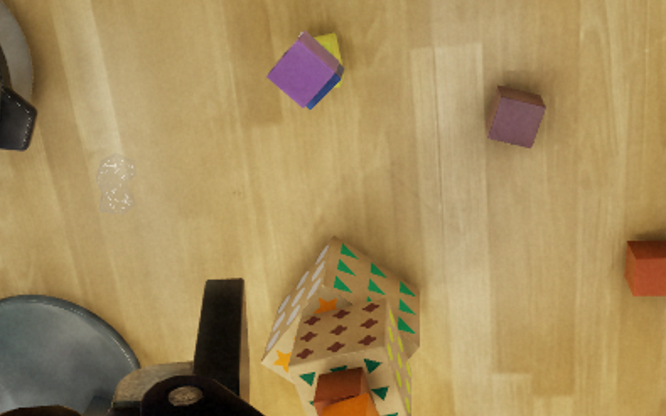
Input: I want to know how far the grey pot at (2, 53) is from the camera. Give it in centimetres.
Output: 47.9 centimetres
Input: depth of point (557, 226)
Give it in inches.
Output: 21.1 inches
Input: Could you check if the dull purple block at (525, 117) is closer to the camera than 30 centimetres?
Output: no
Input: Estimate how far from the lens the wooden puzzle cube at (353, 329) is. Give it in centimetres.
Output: 46.6 centimetres
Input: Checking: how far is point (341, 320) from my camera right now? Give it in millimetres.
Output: 479 millimetres
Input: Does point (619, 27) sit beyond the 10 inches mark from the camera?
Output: yes
